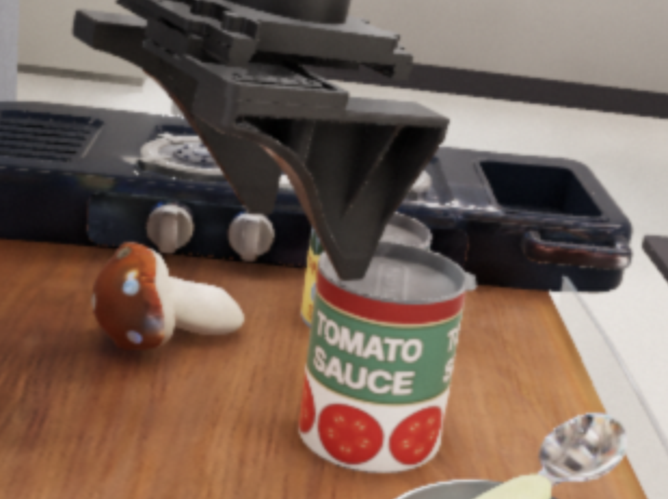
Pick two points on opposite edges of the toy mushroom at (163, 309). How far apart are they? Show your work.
True span: about 4.2 cm
Edge pixels: (141, 349), (181, 279)
Apparent span = sqrt((181 - 141)^2 + (349 - 279)^2) = 81 px
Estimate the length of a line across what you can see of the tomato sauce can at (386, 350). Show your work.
True span: about 10.5 cm
Edge pixels: (371, 472), (400, 244)
Apparent span = sqrt((400 - 371)^2 + (472 - 244)^2) = 230 px
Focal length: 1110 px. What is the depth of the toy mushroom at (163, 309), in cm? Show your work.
Distance from the camera = focal length * true span / apparent span = 1110 * 4.2 / 81 = 57.6 cm
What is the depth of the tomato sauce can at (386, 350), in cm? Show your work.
Distance from the camera = focal length * true span / apparent span = 1110 * 10.5 / 230 = 50.7 cm
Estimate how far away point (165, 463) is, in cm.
47.0
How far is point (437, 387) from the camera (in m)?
0.482
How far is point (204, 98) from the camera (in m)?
0.363
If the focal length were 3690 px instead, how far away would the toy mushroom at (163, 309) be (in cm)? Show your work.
Distance from the camera = focal length * true span / apparent span = 3690 * 4.2 / 81 = 191.3 cm
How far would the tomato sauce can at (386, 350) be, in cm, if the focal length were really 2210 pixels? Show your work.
Distance from the camera = focal length * true span / apparent span = 2210 * 10.5 / 230 = 100.9 cm
